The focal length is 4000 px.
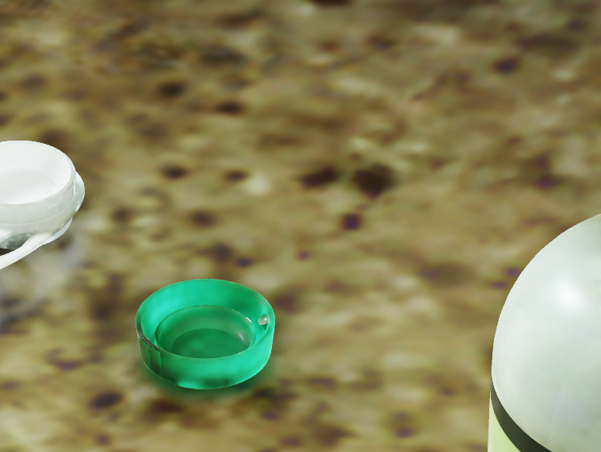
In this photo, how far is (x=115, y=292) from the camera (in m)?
0.932

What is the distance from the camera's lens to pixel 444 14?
1.033 m

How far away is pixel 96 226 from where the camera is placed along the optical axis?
3.131 feet

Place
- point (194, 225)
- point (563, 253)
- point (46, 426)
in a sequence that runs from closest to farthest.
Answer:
point (563, 253), point (46, 426), point (194, 225)

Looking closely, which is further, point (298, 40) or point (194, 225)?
point (298, 40)

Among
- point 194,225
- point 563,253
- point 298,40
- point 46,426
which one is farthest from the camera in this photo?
point 298,40

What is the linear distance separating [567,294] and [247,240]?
0.240 m

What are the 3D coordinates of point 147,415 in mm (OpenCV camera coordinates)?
(-34, 42, 895)

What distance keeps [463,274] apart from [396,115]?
6.9 cm

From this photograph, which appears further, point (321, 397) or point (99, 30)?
point (99, 30)

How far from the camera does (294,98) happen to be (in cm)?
100.1

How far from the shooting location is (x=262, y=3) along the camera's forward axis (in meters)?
1.037

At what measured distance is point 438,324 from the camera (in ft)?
3.028

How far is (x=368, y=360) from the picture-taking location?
91.2 cm

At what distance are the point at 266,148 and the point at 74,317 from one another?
8.3cm

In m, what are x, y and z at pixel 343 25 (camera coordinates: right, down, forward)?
(0.011, -0.052, 1.029)

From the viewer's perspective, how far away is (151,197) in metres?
0.965

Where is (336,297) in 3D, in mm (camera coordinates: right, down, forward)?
(8, 17, 931)

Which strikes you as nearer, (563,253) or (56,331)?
(563,253)

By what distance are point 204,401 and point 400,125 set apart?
0.121m

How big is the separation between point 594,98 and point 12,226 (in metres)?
0.158

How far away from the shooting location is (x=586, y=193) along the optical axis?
0.967 meters

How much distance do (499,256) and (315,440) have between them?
0.272 ft
